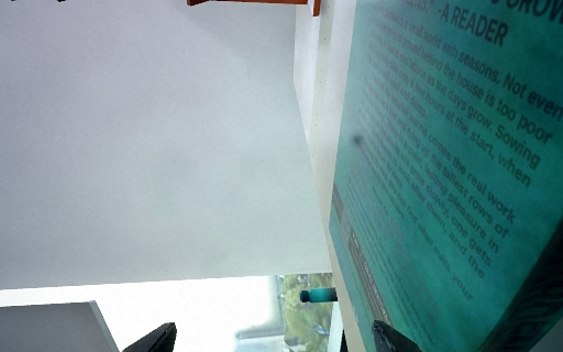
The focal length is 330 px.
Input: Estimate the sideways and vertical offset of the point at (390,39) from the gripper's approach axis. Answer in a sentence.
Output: It's 5.3 cm to the right and 8.6 cm up in the gripper's frame.
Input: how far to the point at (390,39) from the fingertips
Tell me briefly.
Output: 13.2 cm away.
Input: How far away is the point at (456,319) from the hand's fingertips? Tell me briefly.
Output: Looks like 7.2 cm.
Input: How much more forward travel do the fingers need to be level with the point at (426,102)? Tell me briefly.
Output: 4.9 cm forward.
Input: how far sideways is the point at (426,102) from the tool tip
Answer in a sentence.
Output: I'd say 5.8 cm to the right.
